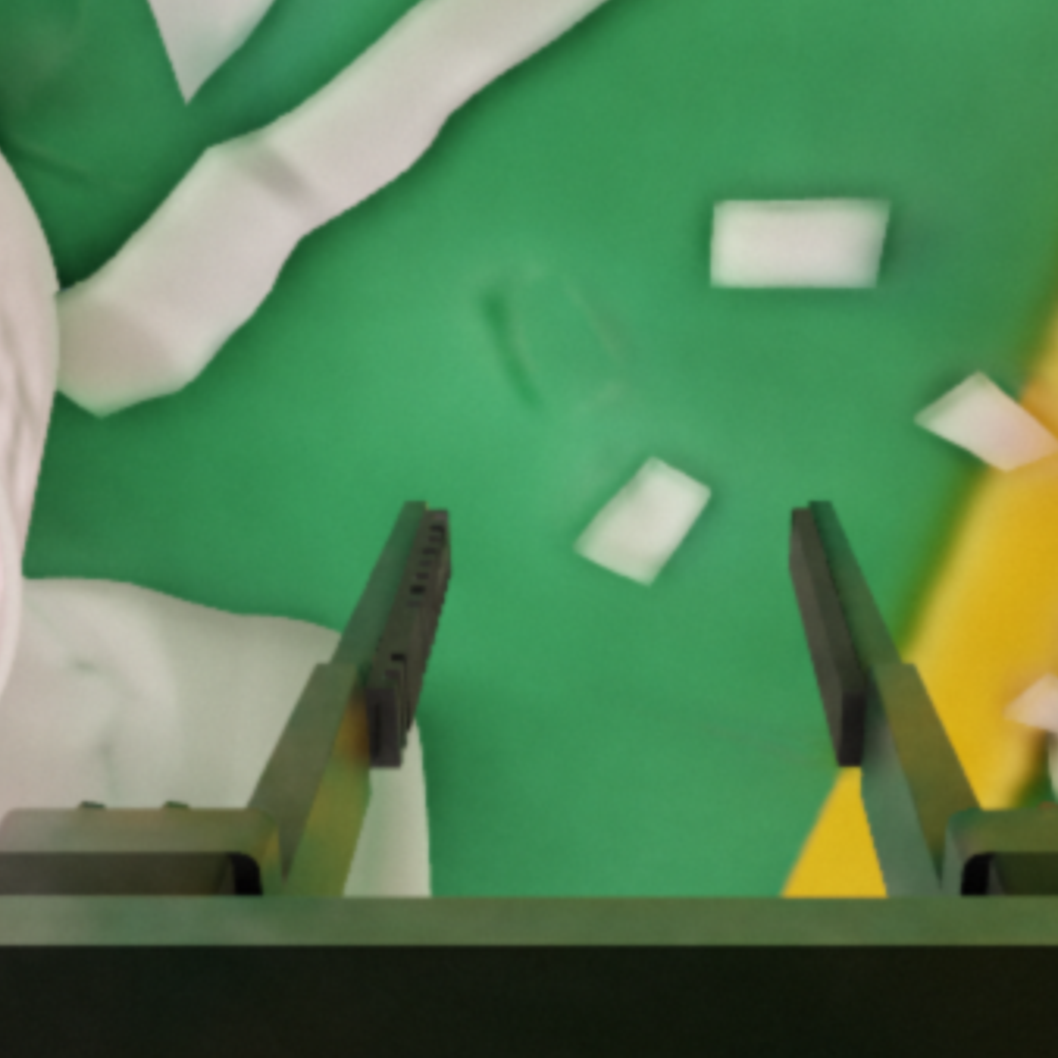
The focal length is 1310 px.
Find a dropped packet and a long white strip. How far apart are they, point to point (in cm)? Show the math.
Dropped packet: pixel (846, 255), depth ≈ 28.9 cm
Long white strip: pixel (133, 305), depth ≈ 28.2 cm
Gap across the image ≈ 15.5 cm
Depth gap = 28.9 − 28.2 = 0.7 cm
Distance = √(gap across the image² + depth gap²) = √(15.5² + 0.7²) = 15.5 cm
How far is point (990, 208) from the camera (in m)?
0.287
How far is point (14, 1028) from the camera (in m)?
0.095
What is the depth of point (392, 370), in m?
0.309
